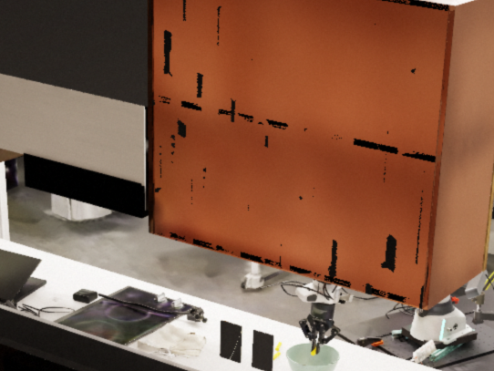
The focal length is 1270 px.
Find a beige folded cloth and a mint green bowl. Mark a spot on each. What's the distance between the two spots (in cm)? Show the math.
Beige folded cloth: pixel (180, 342), depth ≈ 409.6 cm
Mint green bowl: pixel (310, 365), depth ≈ 382.8 cm
Difference across the image ≈ 43.1 cm
Depth difference = 409.6 − 382.8 = 26.8 cm
Total distance = √(difference across the image² + depth difference²) = √(43.1² + 26.8²) = 50.8 cm
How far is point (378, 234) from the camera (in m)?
3.246
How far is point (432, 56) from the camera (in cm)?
300.3
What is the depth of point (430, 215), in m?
3.143
